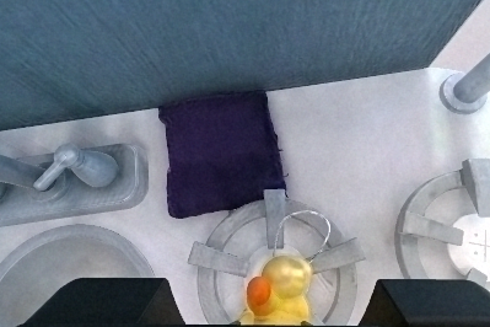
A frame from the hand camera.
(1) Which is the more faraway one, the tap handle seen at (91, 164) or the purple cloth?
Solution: In this photo, of the tap handle seen at (91, 164) and the purple cloth, the more distant one is the purple cloth.
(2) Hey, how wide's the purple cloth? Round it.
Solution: From the image, the width of the purple cloth is estimated at 4 inches.
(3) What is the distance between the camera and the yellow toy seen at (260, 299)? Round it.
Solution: The estimated depth of the yellow toy seen at (260, 299) from the camera is 5 inches.
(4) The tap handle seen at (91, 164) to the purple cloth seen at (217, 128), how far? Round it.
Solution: The tap handle seen at (91, 164) and the purple cloth seen at (217, 128) are 4 inches apart.
